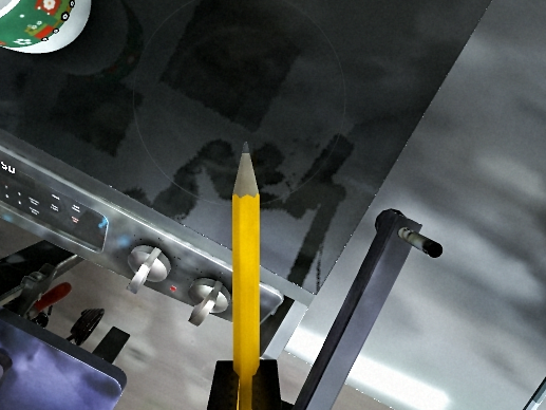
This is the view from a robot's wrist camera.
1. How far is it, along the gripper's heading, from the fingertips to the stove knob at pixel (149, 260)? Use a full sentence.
The approach depth from the fingertips to the stove knob at pixel (149, 260) is about 20.5 centimetres.
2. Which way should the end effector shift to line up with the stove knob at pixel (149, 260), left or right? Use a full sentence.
To bring the tool in line with the stove knob at pixel (149, 260), nudge it left.
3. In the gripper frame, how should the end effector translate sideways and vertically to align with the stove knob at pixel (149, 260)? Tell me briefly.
Go 11.4 centimetres left and 4.9 centimetres down.
